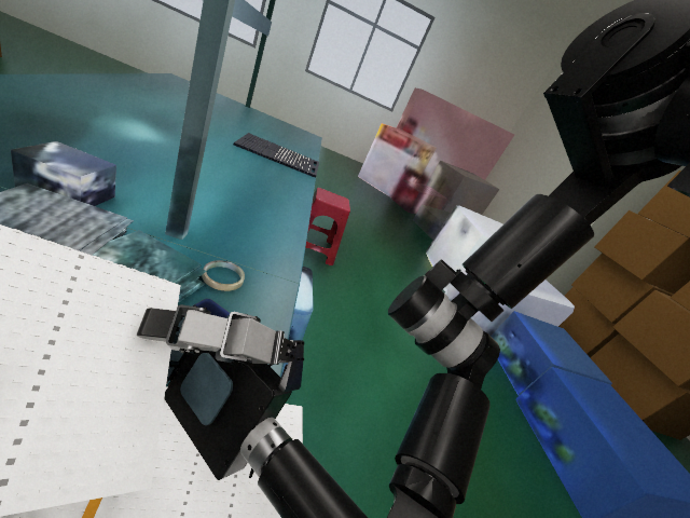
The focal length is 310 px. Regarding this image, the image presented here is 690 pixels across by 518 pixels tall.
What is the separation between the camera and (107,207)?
712 mm

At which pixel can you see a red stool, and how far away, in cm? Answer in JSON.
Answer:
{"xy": [332, 209], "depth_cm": 220.5}

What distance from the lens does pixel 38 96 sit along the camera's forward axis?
104.4 centimetres

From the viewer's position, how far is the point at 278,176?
4.427 feet

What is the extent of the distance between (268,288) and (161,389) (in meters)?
0.454

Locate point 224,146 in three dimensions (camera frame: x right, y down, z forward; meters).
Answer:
(-0.546, -0.510, 1.392)

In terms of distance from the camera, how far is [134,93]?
1.498m

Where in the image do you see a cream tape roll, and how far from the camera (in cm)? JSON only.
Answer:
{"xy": [234, 267], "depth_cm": 70.7}

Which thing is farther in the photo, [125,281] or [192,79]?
[192,79]

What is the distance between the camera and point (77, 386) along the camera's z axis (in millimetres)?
211

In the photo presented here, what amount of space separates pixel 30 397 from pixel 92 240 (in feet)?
1.470

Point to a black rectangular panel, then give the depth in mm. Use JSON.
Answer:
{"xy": [302, 165], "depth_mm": 1580}

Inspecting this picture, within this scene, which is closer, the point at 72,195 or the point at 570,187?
the point at 570,187

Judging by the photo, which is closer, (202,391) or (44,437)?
(44,437)

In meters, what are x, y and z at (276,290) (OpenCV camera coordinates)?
(-0.159, 0.074, 0.716)

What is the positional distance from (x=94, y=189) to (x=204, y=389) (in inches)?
24.00

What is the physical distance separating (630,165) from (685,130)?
89 millimetres

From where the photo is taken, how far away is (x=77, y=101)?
1138 mm

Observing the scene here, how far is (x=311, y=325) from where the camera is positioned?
1763 millimetres

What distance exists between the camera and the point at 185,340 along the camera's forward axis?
0.253 meters
